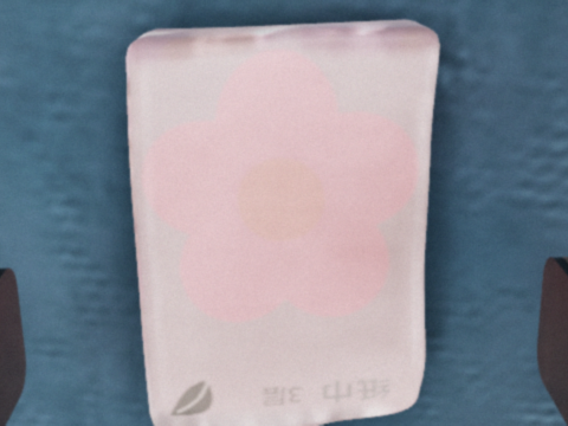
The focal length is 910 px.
Could you estimate how far the white tissue pack seen at <298, 271> is from the camera?
[1] 0.171 m
[2] 0.042 m
[3] 0.021 m
[4] 0.085 m
-> [1] 0.171 m
Range to pixel <181, 81>?
[1] 0.036 m
[2] 0.162 m
[3] 0.076 m
-> [2] 0.162 m
What is the distance between the camera and pixel <380, 49>?
[1] 0.086 m
[2] 0.160 m
[3] 0.299 m
[4] 0.046 m
-> [2] 0.160 m
Tell me the distance between the camera and pixel <276, 311>.
[1] 0.248 m
[2] 0.174 m
-> [2] 0.174 m
what is distance of pixel <192, 405> to the camera
[1] 0.180 m
[2] 0.382 m
-> [1] 0.180 m
Measure the straight-line distance from pixel <192, 405> to the white tissue pack seen at <298, 271>.
[1] 0.059 m
[2] 0.035 m
-> [2] 0.035 m
What is the distance between the camera and pixel <221, 301>?
[1] 0.108 m
[2] 0.173 m
-> [2] 0.173 m
pixel <255, 230> further than 0.4 m from cam
[1] Yes
[2] No
-> [2] No
